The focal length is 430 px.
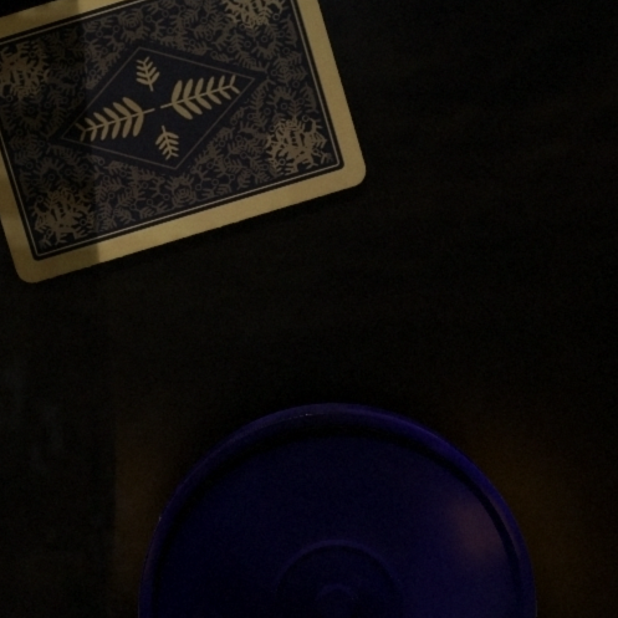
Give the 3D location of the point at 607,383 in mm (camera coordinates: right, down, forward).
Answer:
(74, 19, 108)

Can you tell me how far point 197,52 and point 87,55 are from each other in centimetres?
2.6

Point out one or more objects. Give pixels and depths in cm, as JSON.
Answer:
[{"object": "single playing card", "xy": [132, 134], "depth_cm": 10.5}, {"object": "blue round lid", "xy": [424, 581], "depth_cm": 9.3}]

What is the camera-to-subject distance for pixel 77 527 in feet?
0.332

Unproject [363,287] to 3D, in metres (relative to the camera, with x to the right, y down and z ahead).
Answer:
(0.013, -0.005, 0.107)

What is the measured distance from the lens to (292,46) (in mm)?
107

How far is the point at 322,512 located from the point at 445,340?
2.00 inches

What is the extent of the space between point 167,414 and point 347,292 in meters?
0.054

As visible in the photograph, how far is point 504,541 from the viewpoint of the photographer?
94 mm

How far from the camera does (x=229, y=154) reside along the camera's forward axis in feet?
0.345

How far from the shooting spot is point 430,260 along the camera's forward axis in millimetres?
107

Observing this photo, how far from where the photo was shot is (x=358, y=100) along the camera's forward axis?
0.109 metres

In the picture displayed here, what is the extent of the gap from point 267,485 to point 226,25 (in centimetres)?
10.9

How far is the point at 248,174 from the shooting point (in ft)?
0.345

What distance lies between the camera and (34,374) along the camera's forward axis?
0.336 ft
